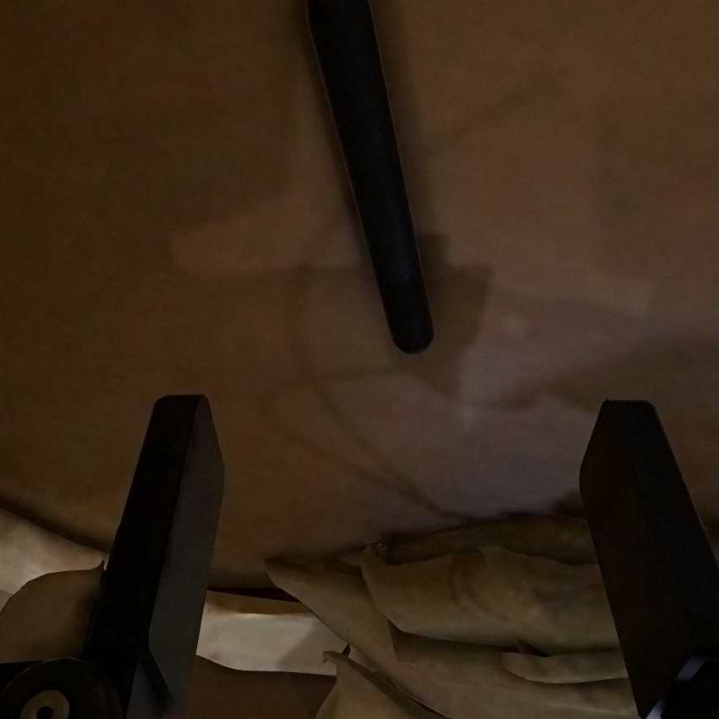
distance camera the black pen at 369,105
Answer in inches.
4.7 in
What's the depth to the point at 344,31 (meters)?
0.110 m
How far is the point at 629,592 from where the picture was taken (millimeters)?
92 mm
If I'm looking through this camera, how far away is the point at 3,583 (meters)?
0.304 m
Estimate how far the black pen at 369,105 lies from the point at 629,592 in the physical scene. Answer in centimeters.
8.7 cm
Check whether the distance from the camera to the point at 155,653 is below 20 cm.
yes
